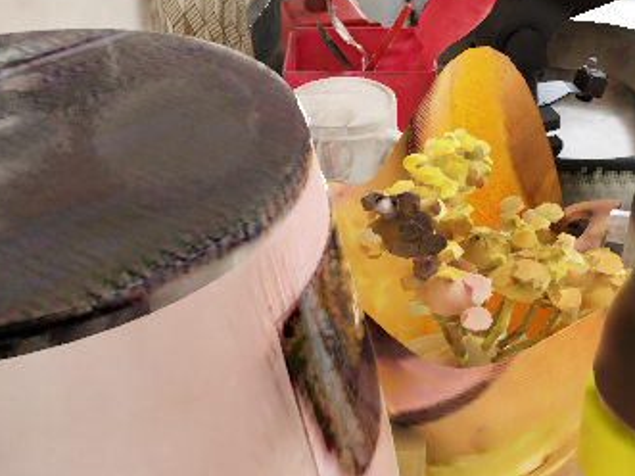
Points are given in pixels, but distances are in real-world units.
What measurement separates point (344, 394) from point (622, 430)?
0.089 m

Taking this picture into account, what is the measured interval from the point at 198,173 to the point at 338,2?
2.352 ft

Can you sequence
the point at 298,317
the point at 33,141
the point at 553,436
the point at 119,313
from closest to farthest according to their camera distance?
the point at 119,313, the point at 298,317, the point at 33,141, the point at 553,436

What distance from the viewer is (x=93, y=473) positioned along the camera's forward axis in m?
0.257

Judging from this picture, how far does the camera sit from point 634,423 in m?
0.318

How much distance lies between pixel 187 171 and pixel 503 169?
0.834 ft

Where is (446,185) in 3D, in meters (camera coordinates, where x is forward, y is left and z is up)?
(0.423, -0.054, 0.022)

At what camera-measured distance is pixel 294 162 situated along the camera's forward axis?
0.978 feet

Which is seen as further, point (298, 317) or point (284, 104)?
point (284, 104)

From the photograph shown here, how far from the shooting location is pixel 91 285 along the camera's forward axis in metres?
0.250

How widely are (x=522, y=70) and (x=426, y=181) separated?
0.600m

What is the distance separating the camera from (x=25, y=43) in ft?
1.249

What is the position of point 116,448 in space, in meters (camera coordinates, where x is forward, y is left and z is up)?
(0.257, 0.051, -0.053)

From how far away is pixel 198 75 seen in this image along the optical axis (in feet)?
1.147

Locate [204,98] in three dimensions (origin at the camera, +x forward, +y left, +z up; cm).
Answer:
(33.4, 3.8, 4.7)

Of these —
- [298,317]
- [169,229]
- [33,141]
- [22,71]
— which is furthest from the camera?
[22,71]

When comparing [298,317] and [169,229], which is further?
[298,317]

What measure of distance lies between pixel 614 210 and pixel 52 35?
22.41 inches

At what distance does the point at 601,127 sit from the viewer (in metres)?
1.237

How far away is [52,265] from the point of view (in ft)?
0.845

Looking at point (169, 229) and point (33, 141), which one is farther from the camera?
point (33, 141)

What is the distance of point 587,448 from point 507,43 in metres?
0.680

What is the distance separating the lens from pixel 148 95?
339mm
